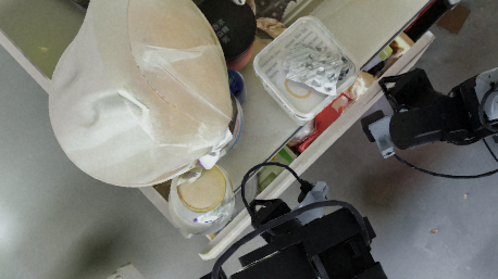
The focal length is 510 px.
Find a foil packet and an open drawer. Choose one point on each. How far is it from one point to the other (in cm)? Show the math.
Foil packet: at (323, 80), depth ≈ 70.5 cm
Open drawer: at (394, 66), depth ≈ 92.7 cm
Difference in the image plane ≈ 18.5 cm
Depth difference = 92.7 - 70.5 = 22.2 cm
Total distance = √(difference in the image plane² + depth difference²) = √(18.5² + 22.2²) = 28.9 cm
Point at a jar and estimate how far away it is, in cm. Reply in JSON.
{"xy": [203, 198], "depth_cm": 69.0}
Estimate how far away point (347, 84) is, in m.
0.712
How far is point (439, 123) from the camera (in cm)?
73.2
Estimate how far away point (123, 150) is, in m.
0.648
